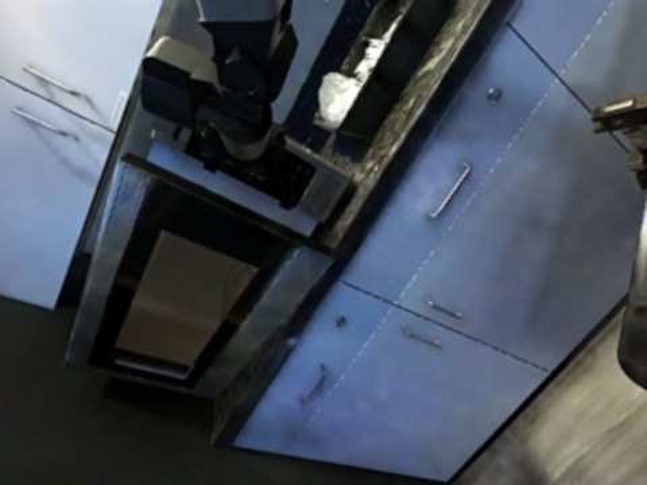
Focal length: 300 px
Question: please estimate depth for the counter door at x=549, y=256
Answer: About 70.0 centimeters from the camera.

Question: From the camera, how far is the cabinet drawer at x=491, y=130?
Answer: Maybe 54.1 centimeters.

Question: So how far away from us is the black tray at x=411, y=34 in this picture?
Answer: Close to 51.7 centimeters.

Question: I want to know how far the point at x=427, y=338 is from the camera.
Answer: It's roughly 70.5 centimeters from the lens.

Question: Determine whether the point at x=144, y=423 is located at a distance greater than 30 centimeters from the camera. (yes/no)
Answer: Yes.

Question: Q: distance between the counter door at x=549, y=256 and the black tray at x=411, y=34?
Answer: Straight line: 55.3 centimeters.

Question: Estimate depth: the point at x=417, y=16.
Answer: 50.7 centimeters.

